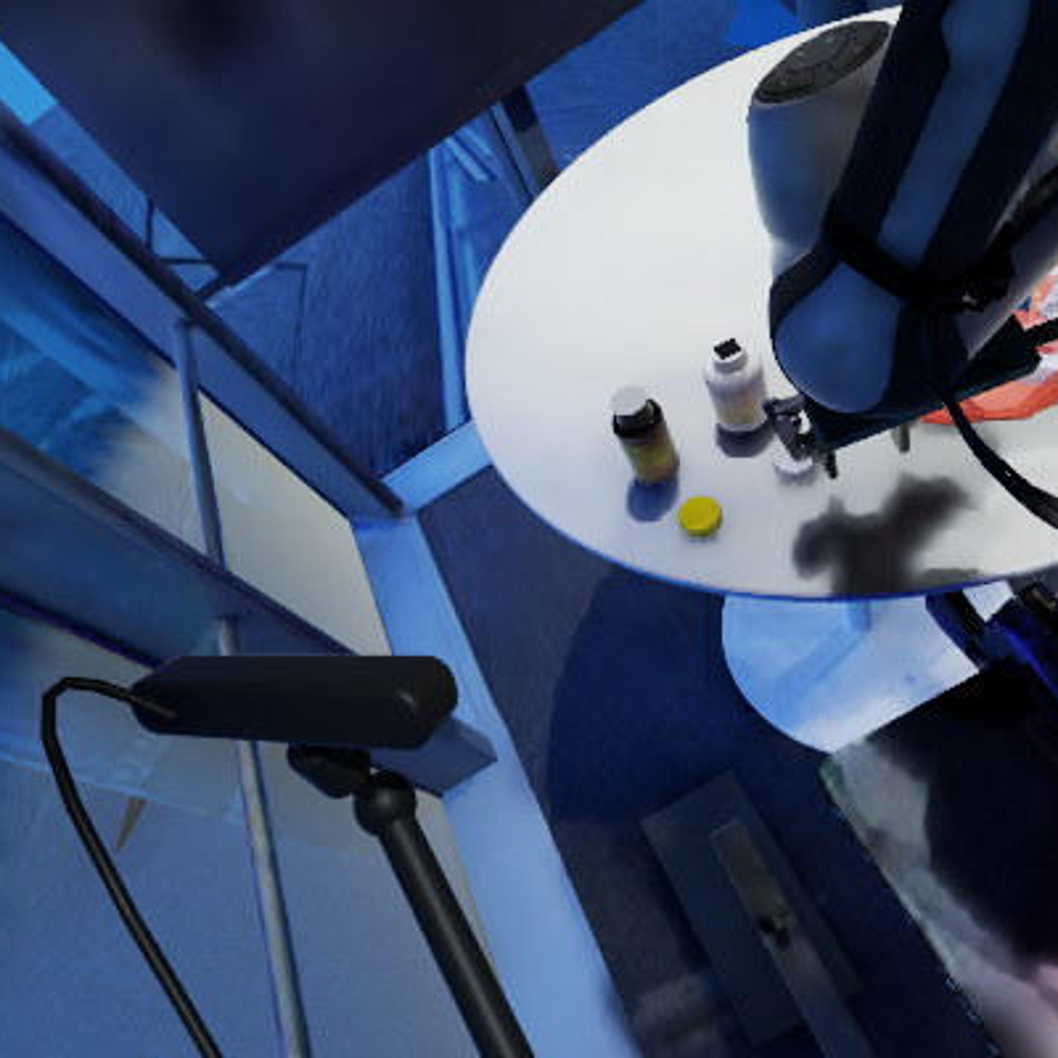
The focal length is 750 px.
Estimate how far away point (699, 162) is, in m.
1.020
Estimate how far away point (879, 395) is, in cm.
36.3
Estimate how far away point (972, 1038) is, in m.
1.255
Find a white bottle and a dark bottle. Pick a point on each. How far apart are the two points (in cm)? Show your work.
White bottle: at (741, 408), depth ≈ 72.8 cm
Dark bottle: at (649, 458), depth ≈ 73.1 cm
Offset across the image ≈ 10.1 cm
Depth offset = 73.1 − 72.8 = 0.3 cm
Straight-line distance = √(offset across the image² + depth offset²) = √(10.1² + 0.3²) = 10.1 cm
